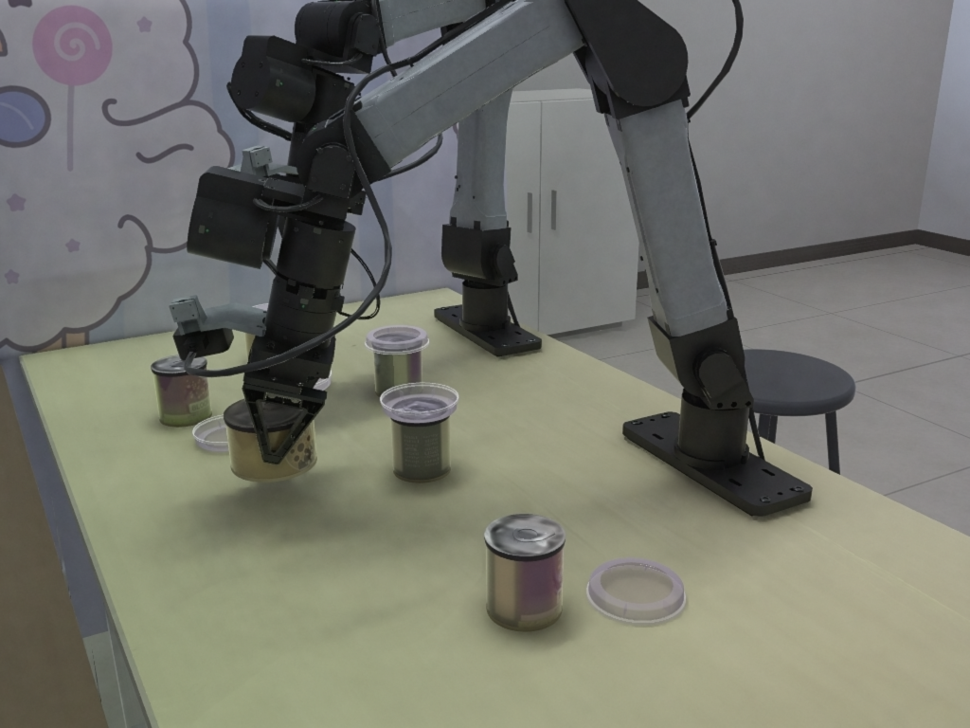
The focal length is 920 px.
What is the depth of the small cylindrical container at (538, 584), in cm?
64.2
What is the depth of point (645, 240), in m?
0.78
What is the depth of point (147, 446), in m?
0.93
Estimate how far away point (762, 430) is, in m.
1.80
